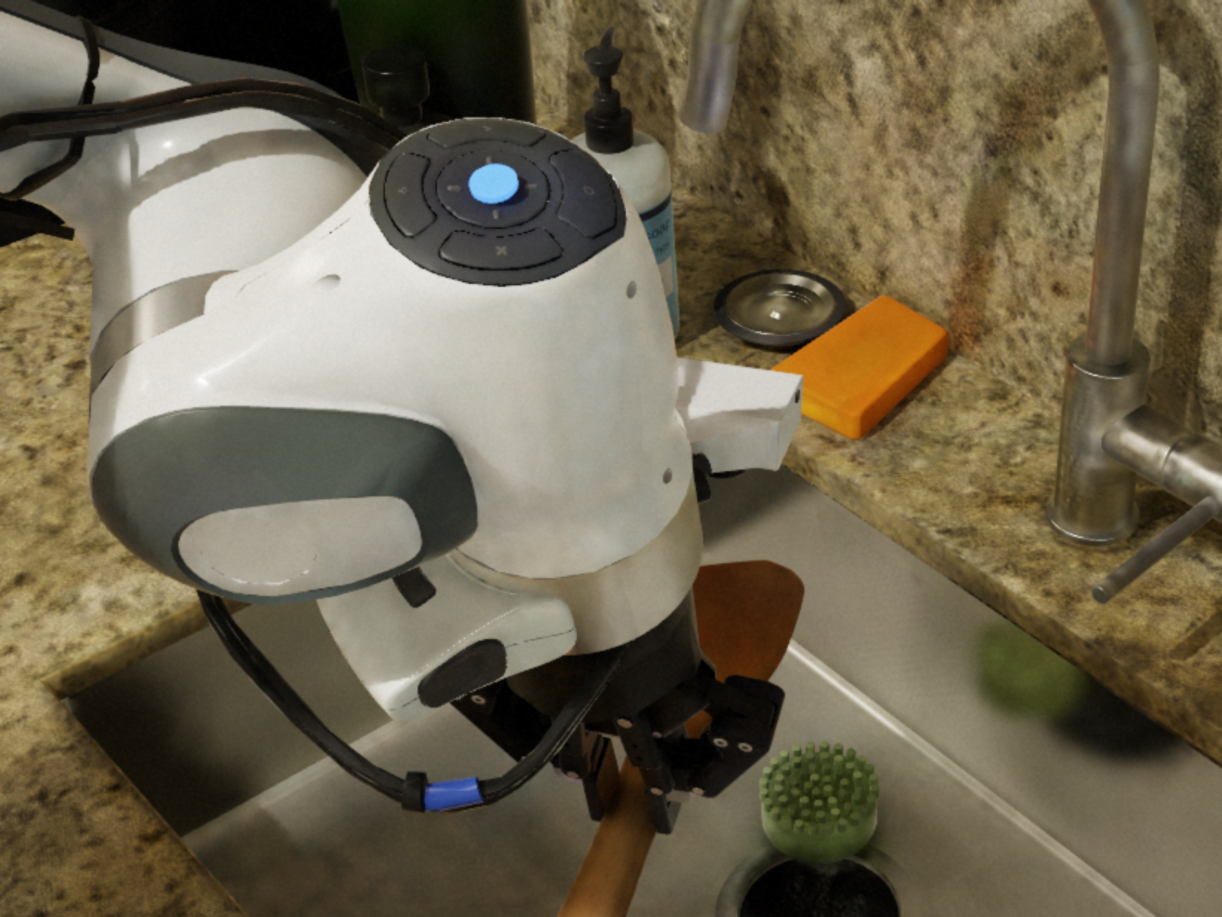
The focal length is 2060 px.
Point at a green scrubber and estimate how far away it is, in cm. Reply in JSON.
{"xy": [834, 812], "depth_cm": 109.5}
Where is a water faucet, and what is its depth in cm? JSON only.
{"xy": [1105, 394], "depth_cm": 101.1}
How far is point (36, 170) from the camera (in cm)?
63.9
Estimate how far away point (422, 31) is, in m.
1.14
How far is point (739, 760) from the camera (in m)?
0.79
